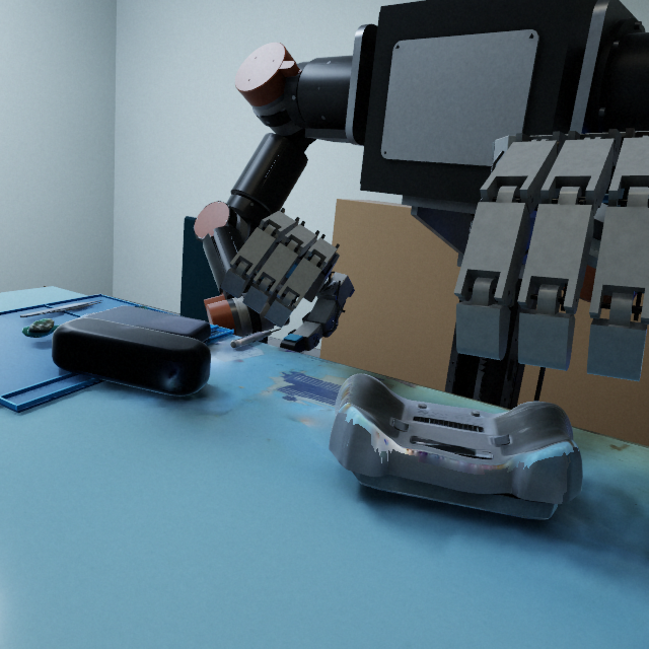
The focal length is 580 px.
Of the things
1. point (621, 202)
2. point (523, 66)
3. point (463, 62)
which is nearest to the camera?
point (621, 202)

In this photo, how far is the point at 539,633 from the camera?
0.272m

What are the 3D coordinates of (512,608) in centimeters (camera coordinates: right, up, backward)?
(9.4, -14.2, -28.7)

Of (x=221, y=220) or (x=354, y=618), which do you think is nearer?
(x=354, y=618)

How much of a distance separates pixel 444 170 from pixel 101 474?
66.6 centimetres

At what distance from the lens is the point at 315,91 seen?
3.379 ft

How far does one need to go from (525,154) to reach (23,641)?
0.353 m

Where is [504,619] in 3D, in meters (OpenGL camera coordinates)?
(0.087, -0.143, -0.279)

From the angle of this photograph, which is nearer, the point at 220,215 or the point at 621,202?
the point at 621,202

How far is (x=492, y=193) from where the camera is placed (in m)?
0.331

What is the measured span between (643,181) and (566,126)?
0.547 meters

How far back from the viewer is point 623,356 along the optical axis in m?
0.284

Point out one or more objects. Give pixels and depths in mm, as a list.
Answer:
- black rounded case (147, 360): 489 mm
- green toothbrush (42, 331): 590 mm

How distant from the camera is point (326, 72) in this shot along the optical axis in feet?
3.337

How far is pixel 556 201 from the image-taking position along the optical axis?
1.031 ft

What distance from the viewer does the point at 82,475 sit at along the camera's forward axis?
0.365 m

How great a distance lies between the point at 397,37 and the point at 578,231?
2.314 feet

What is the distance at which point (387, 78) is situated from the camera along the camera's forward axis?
899mm
